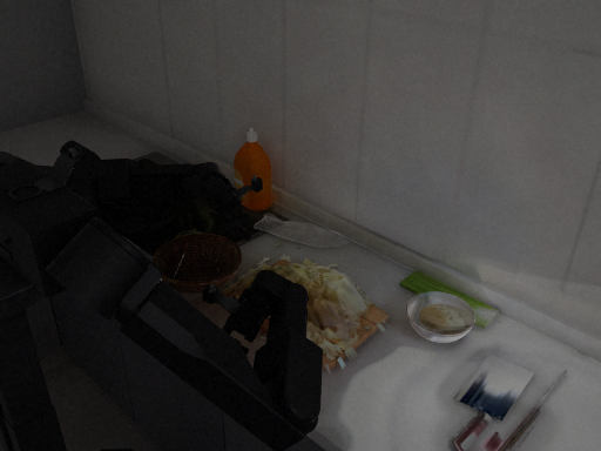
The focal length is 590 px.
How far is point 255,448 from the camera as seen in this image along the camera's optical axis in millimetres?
1457

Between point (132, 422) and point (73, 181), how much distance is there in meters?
1.101

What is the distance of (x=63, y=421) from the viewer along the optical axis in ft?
7.076

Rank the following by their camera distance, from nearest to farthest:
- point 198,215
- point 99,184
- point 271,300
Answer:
point 271,300 → point 99,184 → point 198,215

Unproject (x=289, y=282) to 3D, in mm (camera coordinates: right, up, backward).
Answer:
(-22, -113, -1180)

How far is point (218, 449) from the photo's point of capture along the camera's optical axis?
161.6 centimetres

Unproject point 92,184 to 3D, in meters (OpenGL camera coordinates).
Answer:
(-0.506, 0.098, -1.443)

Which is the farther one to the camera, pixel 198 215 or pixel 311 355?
pixel 198 215

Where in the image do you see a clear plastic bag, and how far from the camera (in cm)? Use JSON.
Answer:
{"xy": [325, 236], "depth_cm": 175.1}

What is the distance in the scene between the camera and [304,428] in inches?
36.51

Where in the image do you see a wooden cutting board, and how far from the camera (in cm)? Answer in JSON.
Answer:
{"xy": [372, 320], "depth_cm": 142.2}

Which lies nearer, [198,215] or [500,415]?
[500,415]

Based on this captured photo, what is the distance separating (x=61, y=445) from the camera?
113.5 centimetres

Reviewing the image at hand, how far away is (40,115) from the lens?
252.2 cm

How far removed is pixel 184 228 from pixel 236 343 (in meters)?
1.297

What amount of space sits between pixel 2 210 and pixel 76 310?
1.195 meters

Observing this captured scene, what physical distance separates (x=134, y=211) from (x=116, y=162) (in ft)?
2.878

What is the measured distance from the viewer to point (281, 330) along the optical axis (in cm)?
106.8

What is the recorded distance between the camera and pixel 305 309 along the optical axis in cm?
112.4
